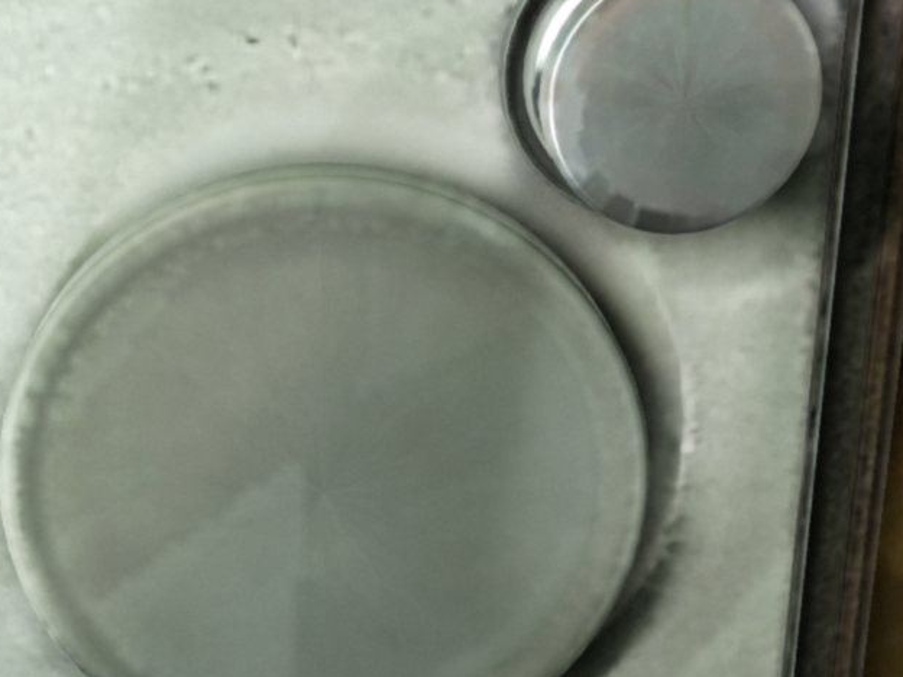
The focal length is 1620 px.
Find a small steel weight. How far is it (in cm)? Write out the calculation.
Pixel: (722, 100)
Opposite edges: (525, 99), (821, 99)
Size in pixels = 821 - 525 = 296 px
Actual size ≈ 1.9 cm
Depth = focal length * actual size / size in pixels = 1620 * 1.9 / 296 = 10.4 cm
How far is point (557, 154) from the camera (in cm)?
10.0
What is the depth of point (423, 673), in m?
0.12
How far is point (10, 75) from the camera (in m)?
0.11
